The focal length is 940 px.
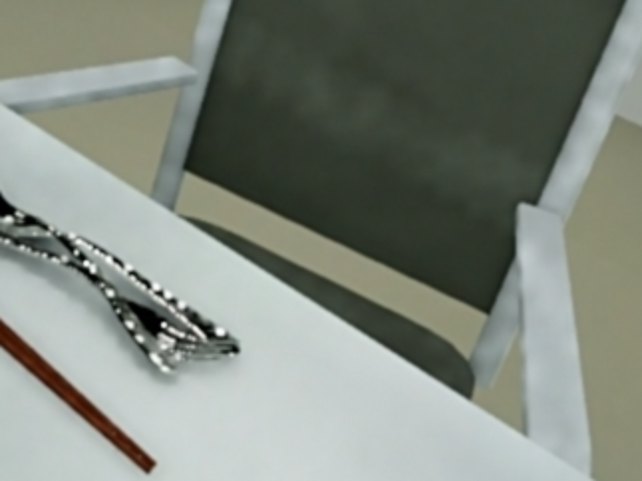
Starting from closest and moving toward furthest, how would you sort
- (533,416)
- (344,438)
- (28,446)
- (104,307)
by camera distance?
(28,446) → (344,438) → (104,307) → (533,416)

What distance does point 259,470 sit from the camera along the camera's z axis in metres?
0.421

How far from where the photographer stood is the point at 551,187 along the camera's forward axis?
978 millimetres

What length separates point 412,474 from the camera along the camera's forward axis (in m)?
0.445

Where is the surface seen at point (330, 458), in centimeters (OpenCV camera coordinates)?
(0.5, 10.0, 44.0)

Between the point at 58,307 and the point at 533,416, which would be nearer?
the point at 58,307

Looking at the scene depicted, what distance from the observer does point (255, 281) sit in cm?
54.6

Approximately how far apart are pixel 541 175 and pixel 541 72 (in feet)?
0.358

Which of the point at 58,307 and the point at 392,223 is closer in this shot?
the point at 58,307

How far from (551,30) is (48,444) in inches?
27.96

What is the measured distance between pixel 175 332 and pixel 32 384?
0.261ft

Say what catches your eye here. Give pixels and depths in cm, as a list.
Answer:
- chair [408,100]: 101.9 cm
- silver fork [12,241]: 49.5 cm
- chopstick [90,418]: 41.4 cm

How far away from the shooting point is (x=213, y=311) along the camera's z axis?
511 mm

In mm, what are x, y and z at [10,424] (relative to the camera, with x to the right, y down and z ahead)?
(-131, 77, 405)

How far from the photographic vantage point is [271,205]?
1.116 meters

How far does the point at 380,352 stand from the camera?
1.704 ft

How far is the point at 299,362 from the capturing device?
493 mm

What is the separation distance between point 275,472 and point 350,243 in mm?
677
